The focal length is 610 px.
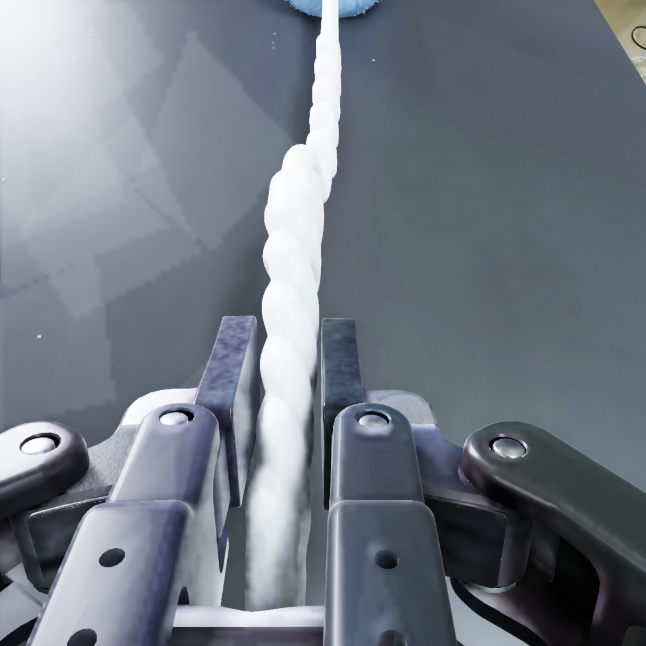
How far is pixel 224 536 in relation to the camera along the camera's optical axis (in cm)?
9.9

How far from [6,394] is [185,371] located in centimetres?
4.8

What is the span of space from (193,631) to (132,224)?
0.163 metres

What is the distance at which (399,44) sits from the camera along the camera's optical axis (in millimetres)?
264

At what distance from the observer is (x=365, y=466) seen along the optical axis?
7.9 cm

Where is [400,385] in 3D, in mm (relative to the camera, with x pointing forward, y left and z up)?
(172, -22, -18)

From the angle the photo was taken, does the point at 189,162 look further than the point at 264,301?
Yes

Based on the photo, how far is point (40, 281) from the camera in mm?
188

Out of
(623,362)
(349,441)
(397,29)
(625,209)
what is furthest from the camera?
(397,29)

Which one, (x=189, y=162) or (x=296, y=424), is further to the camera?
(x=189, y=162)

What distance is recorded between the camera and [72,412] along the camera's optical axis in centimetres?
16.4

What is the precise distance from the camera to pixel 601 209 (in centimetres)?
21.3

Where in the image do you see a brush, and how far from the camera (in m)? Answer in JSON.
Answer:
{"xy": [272, 527], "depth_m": 0.091}

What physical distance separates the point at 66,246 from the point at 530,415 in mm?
152

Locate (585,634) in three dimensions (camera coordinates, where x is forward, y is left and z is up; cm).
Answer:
(8.2, -3.6, -4.2)

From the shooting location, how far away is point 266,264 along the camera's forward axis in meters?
0.130

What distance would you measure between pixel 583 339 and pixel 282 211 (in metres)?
0.107

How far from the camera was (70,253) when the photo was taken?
0.194 meters
